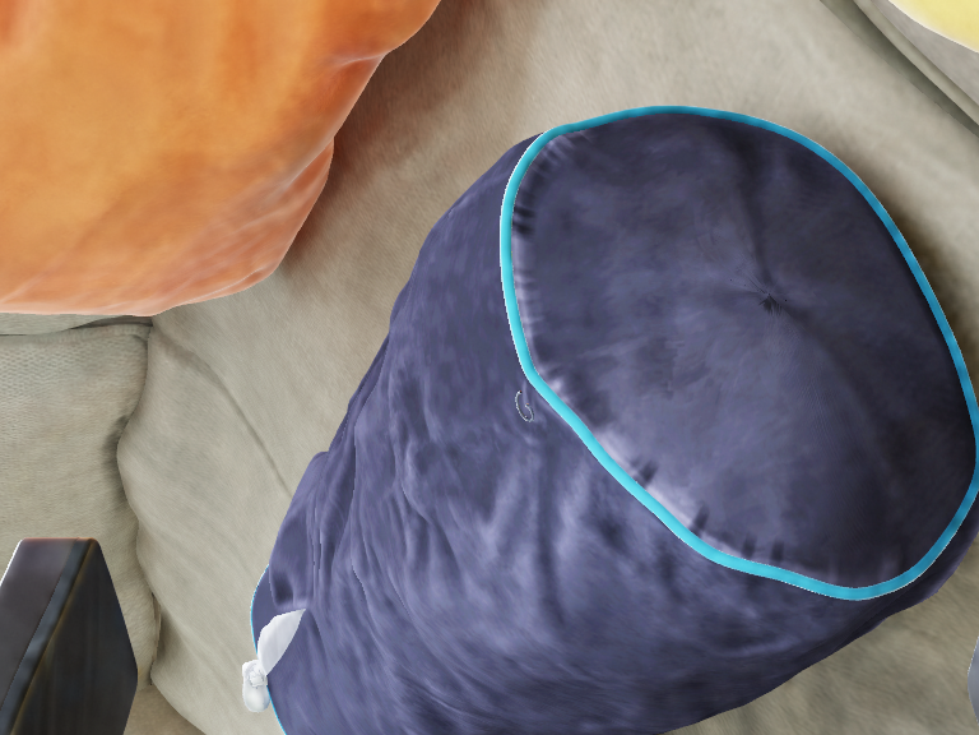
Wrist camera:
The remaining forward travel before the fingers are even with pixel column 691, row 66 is 295 millimetres.
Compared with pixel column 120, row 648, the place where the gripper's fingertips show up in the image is higher.
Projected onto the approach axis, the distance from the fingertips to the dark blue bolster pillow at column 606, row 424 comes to 152 millimetres.
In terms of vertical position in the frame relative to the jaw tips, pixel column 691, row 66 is further up.
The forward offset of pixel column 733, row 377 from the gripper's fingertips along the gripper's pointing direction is 160 millimetres.
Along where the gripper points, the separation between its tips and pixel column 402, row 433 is 203 millimetres.
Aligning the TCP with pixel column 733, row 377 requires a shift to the right.
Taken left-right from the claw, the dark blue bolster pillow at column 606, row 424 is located 11 millimetres right.
